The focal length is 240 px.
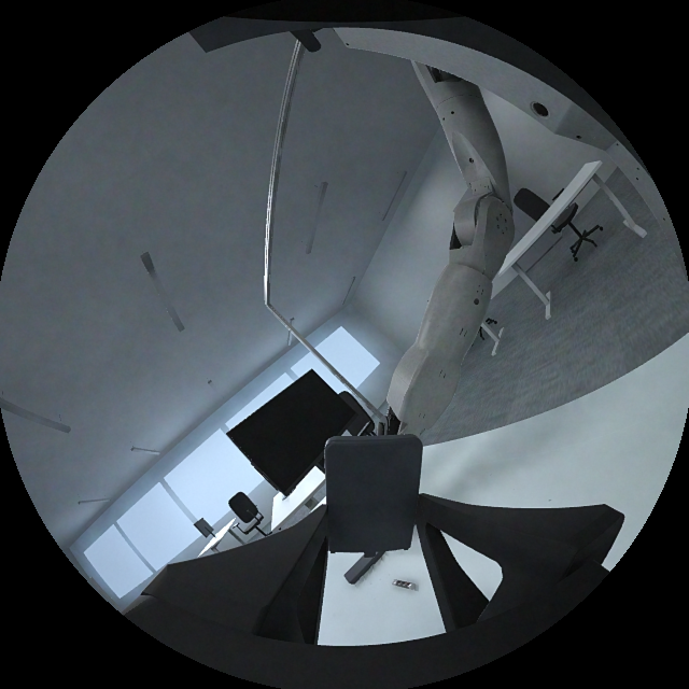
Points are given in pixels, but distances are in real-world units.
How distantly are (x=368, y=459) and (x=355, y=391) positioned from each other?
1094 mm

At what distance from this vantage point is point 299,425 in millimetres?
955

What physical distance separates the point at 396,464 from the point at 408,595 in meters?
0.314

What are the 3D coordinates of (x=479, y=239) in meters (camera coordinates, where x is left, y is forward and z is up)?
(-0.222, 0.328, 0.173)

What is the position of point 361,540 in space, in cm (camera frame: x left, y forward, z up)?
(-0.7, 7.9, -8.4)

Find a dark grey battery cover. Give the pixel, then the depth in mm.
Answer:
[364, 518], 80 mm

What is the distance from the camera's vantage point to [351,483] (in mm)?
82

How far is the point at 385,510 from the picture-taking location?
80 millimetres

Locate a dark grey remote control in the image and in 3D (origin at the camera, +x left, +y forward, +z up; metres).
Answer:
(360, 565), at (-0.028, 0.304, -0.398)

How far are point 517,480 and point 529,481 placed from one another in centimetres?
2.3

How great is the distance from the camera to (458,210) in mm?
367

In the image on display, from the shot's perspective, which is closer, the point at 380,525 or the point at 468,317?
the point at 380,525

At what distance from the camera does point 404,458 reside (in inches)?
3.23

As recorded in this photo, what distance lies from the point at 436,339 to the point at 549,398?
153.4cm

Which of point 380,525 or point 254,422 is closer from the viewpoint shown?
point 380,525

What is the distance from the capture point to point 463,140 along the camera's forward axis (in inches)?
11.98

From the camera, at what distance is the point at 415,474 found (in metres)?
0.082

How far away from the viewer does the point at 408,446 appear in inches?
3.24

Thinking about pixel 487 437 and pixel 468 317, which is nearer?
pixel 468 317
